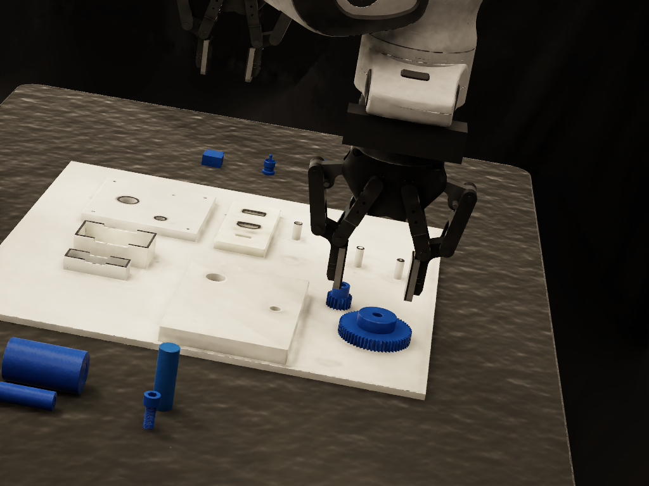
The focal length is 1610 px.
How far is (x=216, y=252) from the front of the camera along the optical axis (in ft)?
4.82

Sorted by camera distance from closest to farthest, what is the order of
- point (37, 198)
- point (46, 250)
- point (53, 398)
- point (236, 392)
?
point (53, 398) < point (236, 392) < point (46, 250) < point (37, 198)

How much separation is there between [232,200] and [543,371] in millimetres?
402

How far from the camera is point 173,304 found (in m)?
1.31

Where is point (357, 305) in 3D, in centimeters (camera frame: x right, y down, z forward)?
(2.9, 5.5, 140.5)

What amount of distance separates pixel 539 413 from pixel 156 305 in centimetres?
32.6

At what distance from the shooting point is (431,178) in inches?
49.99

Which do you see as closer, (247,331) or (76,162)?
(247,331)

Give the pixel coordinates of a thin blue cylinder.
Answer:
[22,398]

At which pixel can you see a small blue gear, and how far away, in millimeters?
(342, 302), 1386 millimeters

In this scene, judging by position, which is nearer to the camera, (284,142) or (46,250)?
(46,250)

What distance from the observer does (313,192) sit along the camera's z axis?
1279mm

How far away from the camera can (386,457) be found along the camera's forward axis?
1.17 meters

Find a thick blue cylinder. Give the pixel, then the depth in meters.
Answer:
(66, 365), 1.168 meters

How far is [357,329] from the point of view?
133.3 centimetres

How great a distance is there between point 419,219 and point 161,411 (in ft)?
0.85

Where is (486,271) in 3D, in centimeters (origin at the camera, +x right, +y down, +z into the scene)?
(15.6, 2.7, 154.8)

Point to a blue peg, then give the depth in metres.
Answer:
(168, 357), 1.164 metres

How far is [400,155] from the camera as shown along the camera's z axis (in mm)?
1237

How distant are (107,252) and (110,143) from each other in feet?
1.13

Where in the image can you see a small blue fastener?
[151, 402]

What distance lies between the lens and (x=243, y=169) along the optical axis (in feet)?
5.63

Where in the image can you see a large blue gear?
[384,326]
